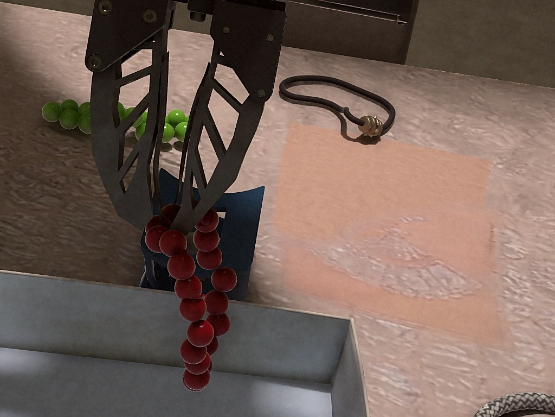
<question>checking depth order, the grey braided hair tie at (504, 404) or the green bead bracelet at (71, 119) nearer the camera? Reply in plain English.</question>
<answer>The grey braided hair tie, by the look of it.</answer>
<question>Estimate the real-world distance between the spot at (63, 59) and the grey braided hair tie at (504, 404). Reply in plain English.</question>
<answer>0.330 meters</answer>
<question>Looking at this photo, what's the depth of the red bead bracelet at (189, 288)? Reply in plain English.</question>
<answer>About 0.574 meters from the camera.</answer>
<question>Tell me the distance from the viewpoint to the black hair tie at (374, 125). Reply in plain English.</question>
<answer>I'd say 0.851 meters.</answer>
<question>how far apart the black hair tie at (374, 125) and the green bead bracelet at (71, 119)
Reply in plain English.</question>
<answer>My estimate is 0.156 meters.</answer>
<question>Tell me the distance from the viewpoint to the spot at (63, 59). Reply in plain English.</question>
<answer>Looks like 0.881 meters.</answer>
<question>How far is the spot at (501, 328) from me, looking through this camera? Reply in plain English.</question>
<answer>0.737 meters from the camera.</answer>
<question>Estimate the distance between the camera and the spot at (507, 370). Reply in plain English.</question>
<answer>Its depth is about 0.712 meters.</answer>
